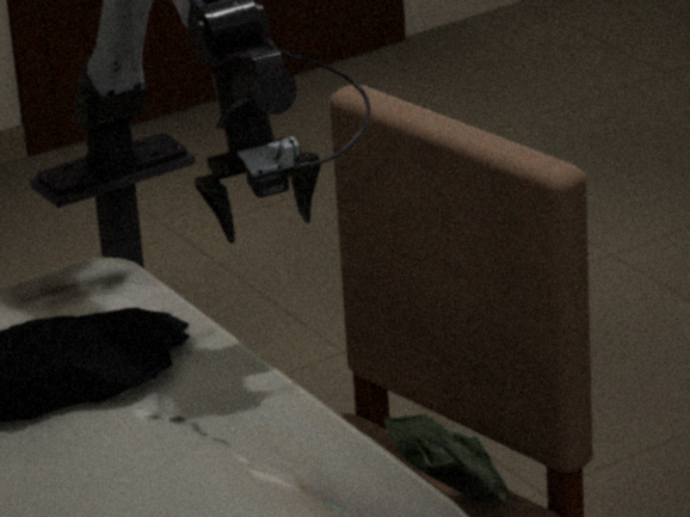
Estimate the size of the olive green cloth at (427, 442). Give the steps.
Actual size ≈ 19.2 cm
Edge pixels: (384, 418), (507, 486)
Apparent size = √((507 - 384)² + (486 - 418)²) = 141 px
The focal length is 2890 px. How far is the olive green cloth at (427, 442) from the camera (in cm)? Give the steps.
Distance = focal length × actual size / apparent size = 2890 × 19.2 / 141 = 393.5 cm
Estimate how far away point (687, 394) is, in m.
4.948
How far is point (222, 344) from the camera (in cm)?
357.6
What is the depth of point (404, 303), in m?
3.848
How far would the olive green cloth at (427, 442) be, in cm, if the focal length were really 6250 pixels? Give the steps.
Distance = focal length × actual size / apparent size = 6250 × 19.2 / 141 = 851.1 cm
